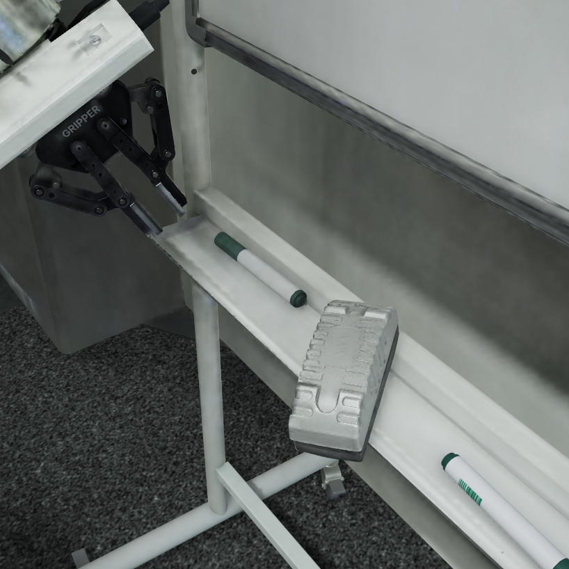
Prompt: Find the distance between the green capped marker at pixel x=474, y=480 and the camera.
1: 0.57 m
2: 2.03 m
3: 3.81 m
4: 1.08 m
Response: 1

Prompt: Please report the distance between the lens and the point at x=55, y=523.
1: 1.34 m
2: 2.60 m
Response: 1

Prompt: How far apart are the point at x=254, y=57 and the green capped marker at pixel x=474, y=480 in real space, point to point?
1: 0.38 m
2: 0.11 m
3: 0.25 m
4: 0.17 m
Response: 1

